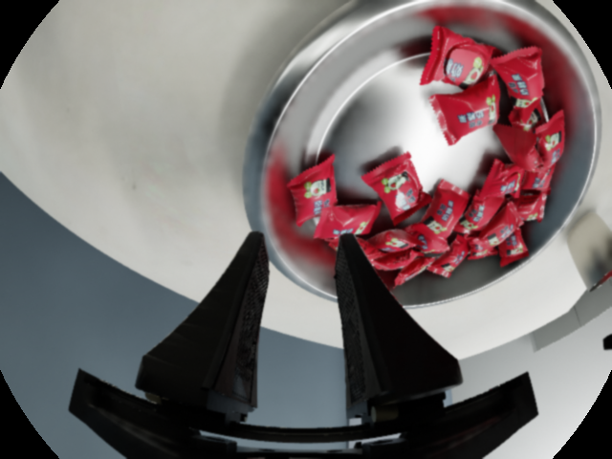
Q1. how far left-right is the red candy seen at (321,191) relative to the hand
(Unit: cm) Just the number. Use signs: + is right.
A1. +1.1

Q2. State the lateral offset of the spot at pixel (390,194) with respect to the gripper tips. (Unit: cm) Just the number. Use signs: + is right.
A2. +5.0

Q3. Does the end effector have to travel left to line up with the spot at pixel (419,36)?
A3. No

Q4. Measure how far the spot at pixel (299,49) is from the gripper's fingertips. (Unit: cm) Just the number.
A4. 8.2

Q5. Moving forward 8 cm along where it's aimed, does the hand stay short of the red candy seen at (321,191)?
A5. No

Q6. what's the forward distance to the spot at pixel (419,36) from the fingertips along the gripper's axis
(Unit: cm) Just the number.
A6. 3.3

